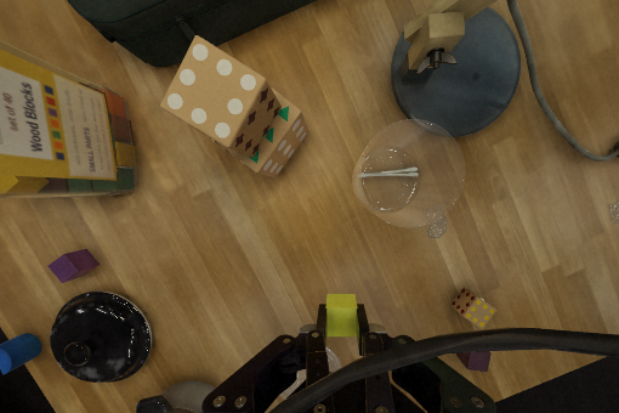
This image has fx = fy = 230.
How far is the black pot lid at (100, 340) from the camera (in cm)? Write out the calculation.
Physical span ≈ 11.2 cm
Edges: (100, 291), (100, 382)
Span in the image = 382 - 291 = 91 px
Distance = focal length · physical span / span in the image = 230 · 11.2 / 91 = 28.3 cm
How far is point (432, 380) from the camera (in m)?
0.122
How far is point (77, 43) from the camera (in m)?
0.266
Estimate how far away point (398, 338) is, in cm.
14.9
